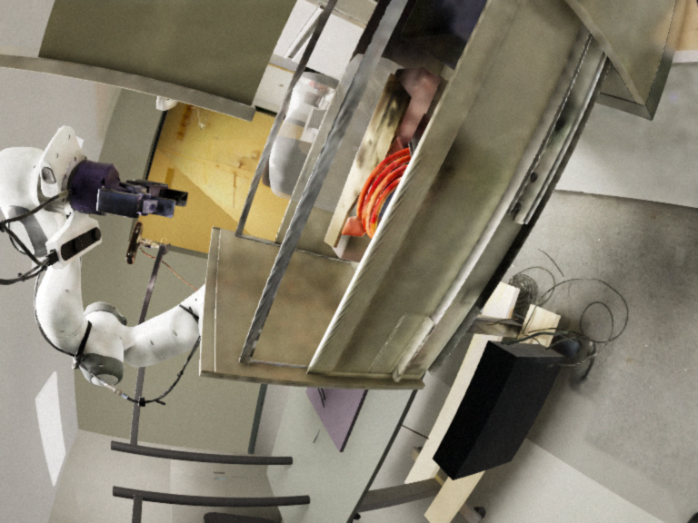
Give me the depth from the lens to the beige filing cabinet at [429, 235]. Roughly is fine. 0.32 m
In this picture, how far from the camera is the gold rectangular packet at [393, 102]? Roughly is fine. 0.44 m
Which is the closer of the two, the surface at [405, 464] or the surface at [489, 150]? The surface at [489, 150]
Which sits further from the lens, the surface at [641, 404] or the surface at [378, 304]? The surface at [641, 404]
